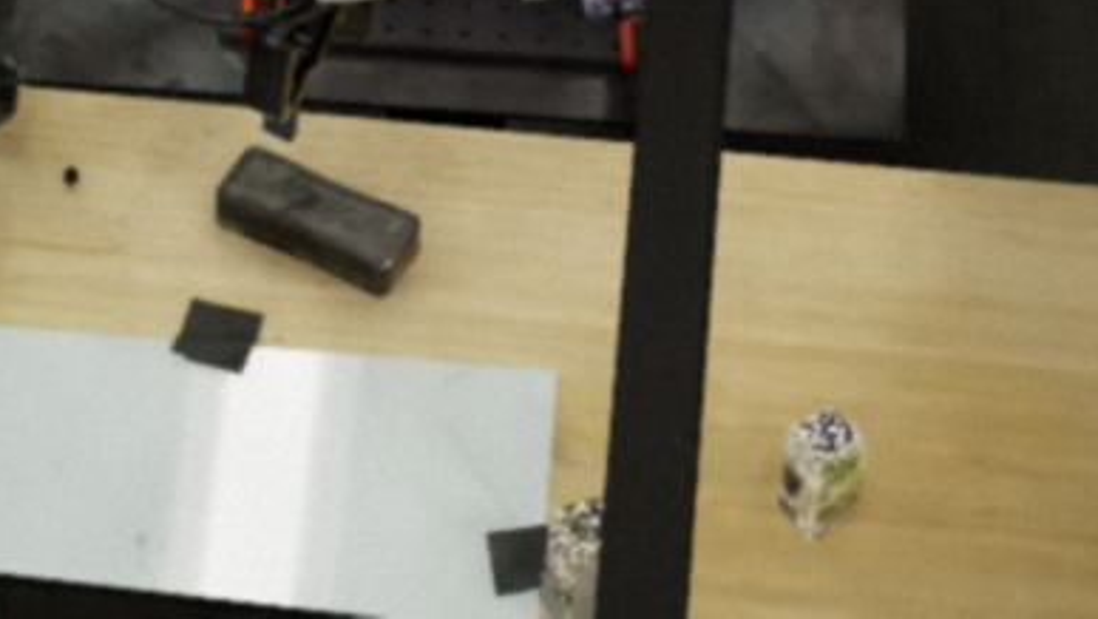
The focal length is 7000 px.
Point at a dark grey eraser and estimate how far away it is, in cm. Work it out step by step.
Position in the image: (324, 237)
Endpoints: (224, 178), (410, 262)
Apparent span = √((410 - 224)² + (262 - 178)²) = 204 px
True span ≈ 13.1 cm
Depth = focal length · true span / apparent span = 7000 · 13.1 / 204 = 449.5 cm
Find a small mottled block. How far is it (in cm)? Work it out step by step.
Position in the image: (832, 444)
Endpoints: (783, 467), (862, 478)
Apparent span = √((862 - 783)² + (478 - 467)²) = 80 px
True span ≈ 4.9 cm
Depth = focal length · true span / apparent span = 7000 · 4.9 / 80 = 428.8 cm
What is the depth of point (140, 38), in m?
4.63
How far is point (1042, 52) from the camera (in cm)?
560.3
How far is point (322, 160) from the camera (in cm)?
451.3
